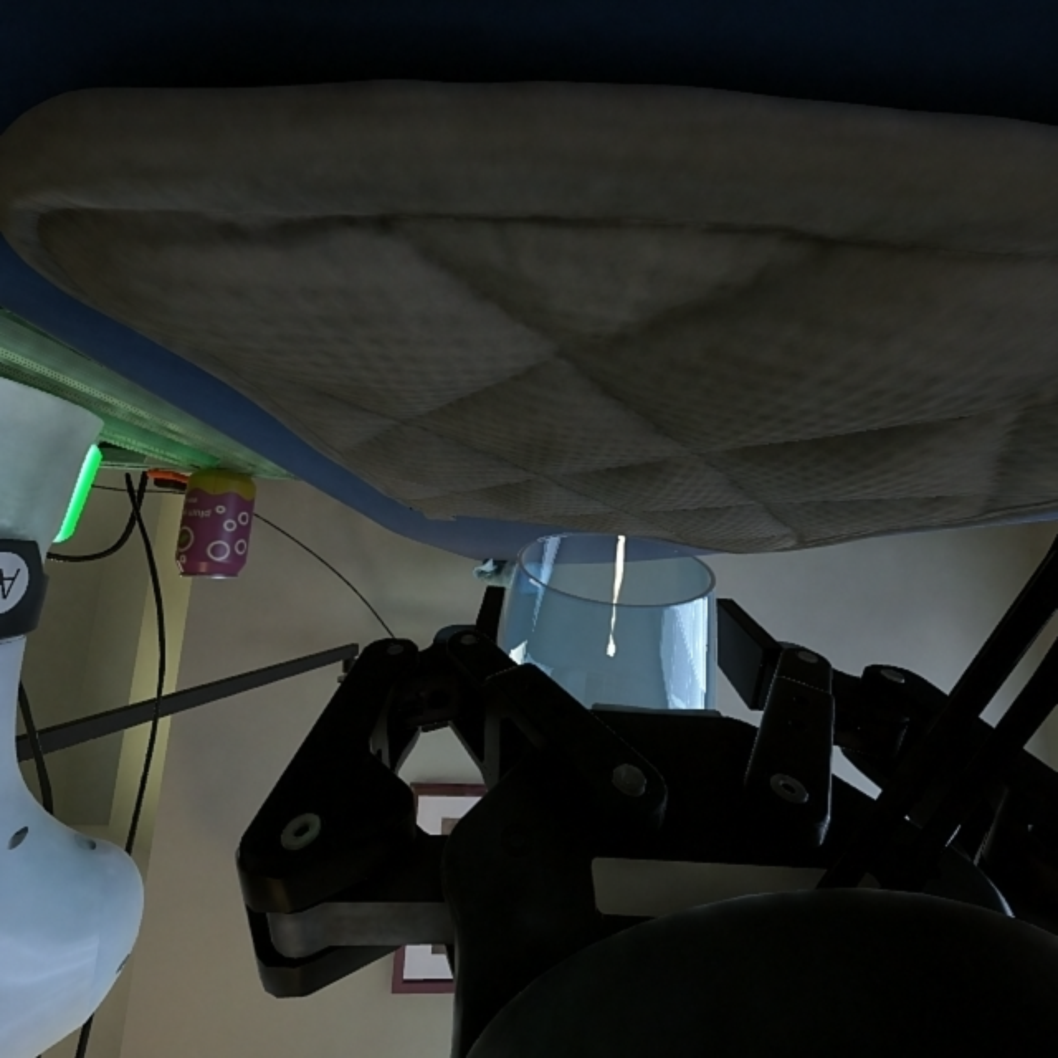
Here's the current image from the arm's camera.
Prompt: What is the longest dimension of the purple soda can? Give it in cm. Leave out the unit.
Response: 11.6

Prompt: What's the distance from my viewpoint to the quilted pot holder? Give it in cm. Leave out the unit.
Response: 4.5

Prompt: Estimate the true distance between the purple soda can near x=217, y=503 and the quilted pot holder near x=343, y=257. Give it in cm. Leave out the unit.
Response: 50.1

